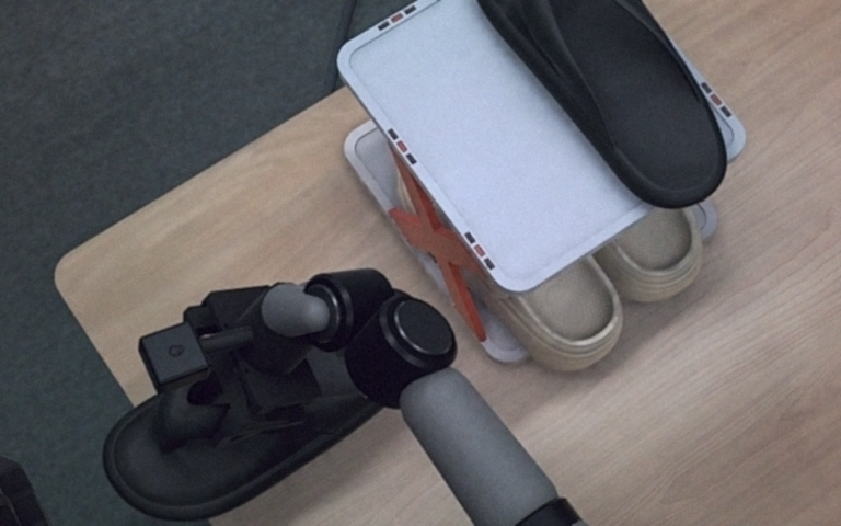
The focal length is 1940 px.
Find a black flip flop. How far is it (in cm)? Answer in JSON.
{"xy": [615, 83], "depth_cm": 153.9}
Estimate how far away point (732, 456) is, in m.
1.622
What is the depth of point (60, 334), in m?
2.331
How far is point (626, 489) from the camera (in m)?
1.612
